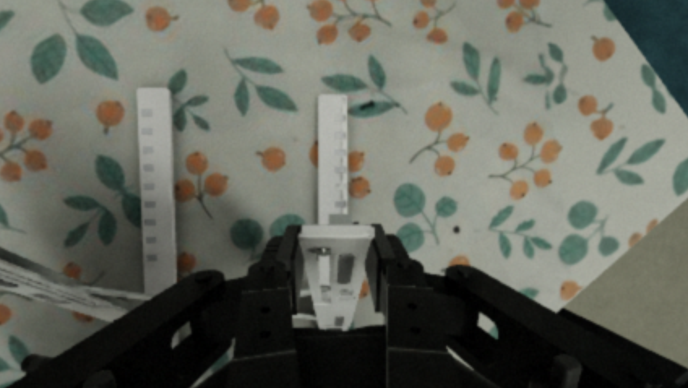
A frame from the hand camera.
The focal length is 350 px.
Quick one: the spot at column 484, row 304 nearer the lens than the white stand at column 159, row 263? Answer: Yes.
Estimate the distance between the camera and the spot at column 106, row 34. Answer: About 32.8 cm.
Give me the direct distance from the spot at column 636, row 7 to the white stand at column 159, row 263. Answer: About 55.1 cm.
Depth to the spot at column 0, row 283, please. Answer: About 17.4 cm.
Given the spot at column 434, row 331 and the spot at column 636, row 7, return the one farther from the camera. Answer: The spot at column 636, row 7.
